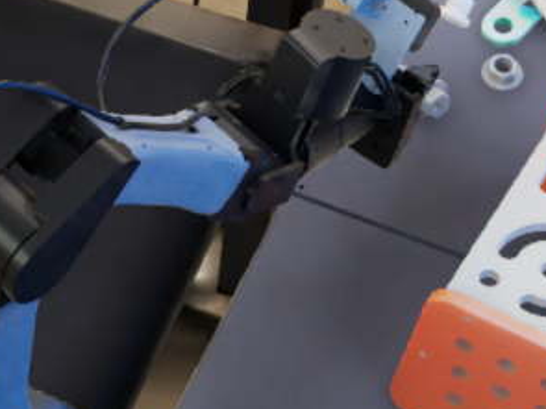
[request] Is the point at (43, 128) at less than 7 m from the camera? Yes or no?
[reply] yes
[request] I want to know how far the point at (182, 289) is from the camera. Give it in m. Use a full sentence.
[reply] The camera is separated from the point at (182, 289) by 4.42 m.
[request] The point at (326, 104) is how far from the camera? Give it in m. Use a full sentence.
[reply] In this image, the depth of the point at (326, 104) is roughly 3.97 m.
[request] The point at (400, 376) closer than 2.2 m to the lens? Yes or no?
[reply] no
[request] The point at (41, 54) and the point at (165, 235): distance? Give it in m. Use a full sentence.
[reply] The 3D distance between the point at (41, 54) and the point at (165, 235) comes to 0.20 m.
